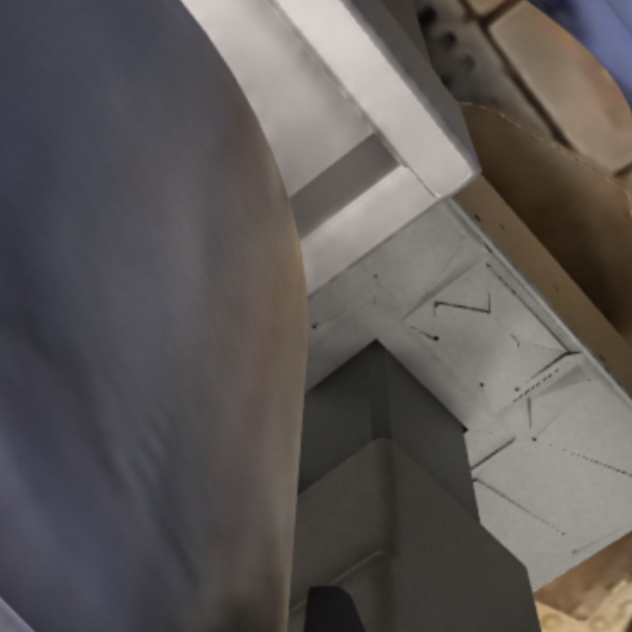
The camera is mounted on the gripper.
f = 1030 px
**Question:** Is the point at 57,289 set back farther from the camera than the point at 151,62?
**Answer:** No

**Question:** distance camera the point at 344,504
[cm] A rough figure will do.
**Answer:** 65cm

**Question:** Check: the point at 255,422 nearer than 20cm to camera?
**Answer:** Yes

